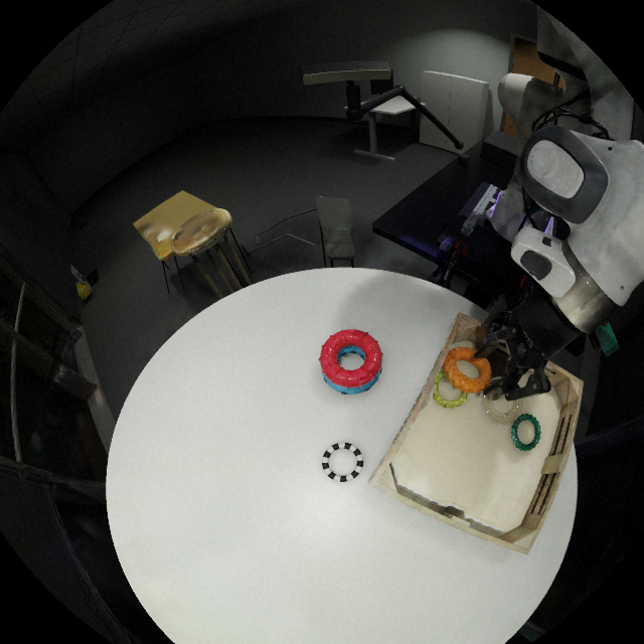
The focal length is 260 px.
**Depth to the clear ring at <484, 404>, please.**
346 mm

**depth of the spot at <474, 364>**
389 mm

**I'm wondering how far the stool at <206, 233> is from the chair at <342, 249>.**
723 mm

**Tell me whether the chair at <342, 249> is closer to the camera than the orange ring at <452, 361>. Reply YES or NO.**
NO

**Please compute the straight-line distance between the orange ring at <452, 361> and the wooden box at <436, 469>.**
169 mm

